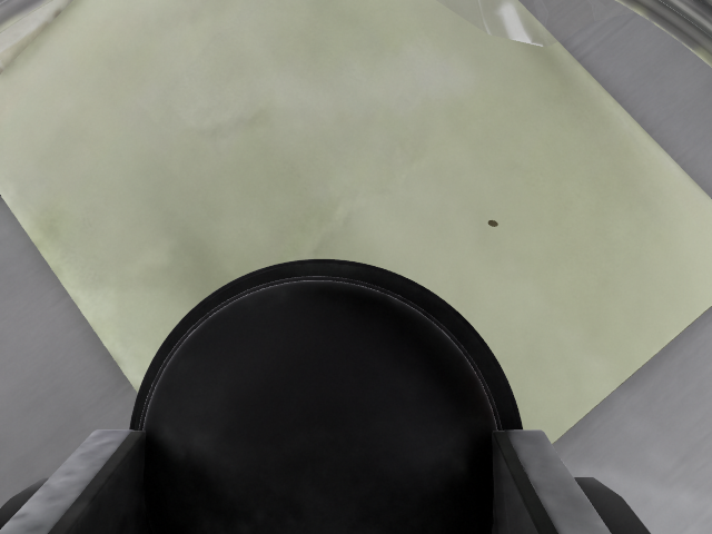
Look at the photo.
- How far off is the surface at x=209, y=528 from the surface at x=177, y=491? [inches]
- 0.2 inches.
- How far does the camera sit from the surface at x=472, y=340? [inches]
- 4.2 inches.
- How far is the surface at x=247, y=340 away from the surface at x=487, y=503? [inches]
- 1.4 inches.
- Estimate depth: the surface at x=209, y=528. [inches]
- 3.2 inches.
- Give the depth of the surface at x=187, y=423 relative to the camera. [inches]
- 3.3 inches.
